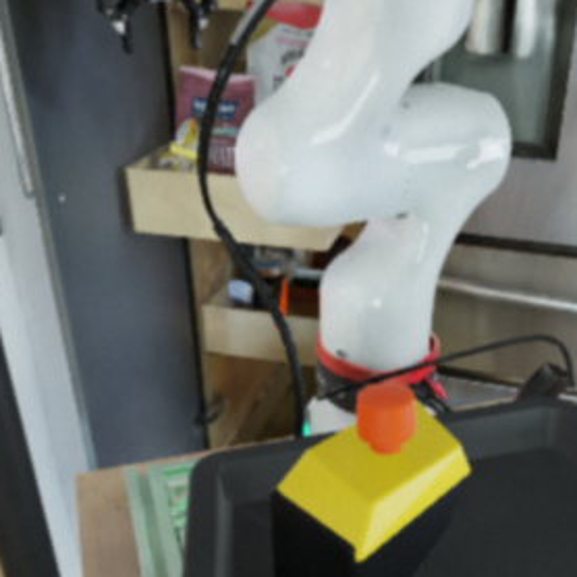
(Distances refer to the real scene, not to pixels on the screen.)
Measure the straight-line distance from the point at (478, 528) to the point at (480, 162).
about 32 centimetres
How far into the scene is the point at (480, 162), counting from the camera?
about 70 centimetres
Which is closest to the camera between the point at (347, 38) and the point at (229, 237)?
the point at (347, 38)
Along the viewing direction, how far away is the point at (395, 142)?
about 66 centimetres
